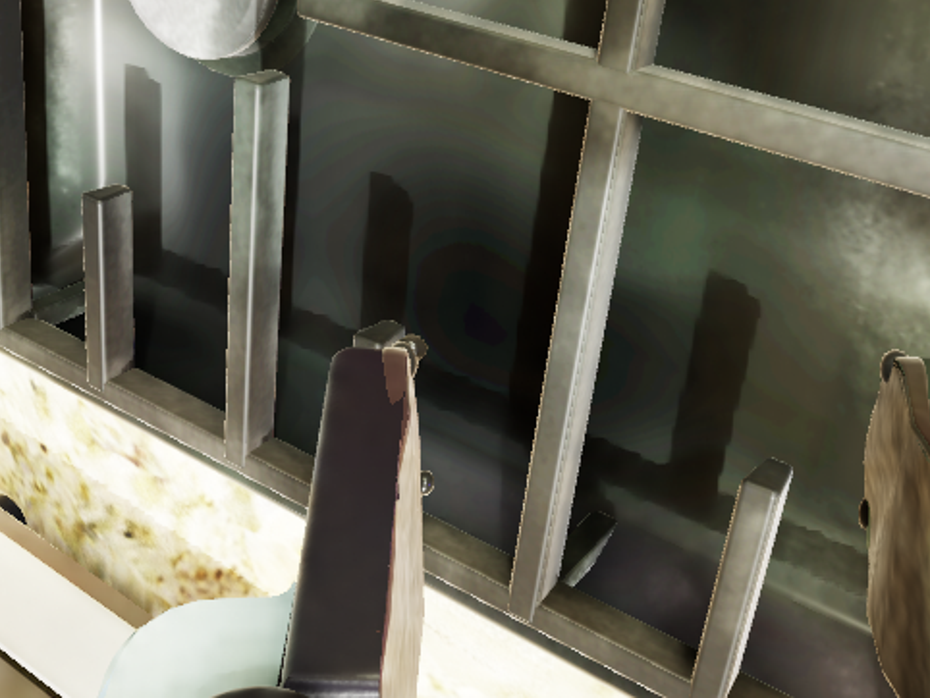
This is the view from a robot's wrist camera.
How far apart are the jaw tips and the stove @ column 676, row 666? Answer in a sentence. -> It's 7.0 inches.
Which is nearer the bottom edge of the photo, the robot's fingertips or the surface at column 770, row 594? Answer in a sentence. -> The surface at column 770, row 594 is nearer the bottom of the photo than the robot's fingertips.
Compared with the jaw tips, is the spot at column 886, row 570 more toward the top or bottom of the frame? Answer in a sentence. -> The spot at column 886, row 570 is nearer the bottom of the frame than the jaw tips.
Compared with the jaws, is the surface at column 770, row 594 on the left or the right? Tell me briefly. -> Right for the surface at column 770, row 594.
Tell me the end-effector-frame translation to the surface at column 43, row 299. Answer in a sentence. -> The gripper should go 6.3 inches left, 5.1 inches down and 9.4 inches forward.
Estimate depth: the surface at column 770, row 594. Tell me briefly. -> Maybe 11.9 inches.
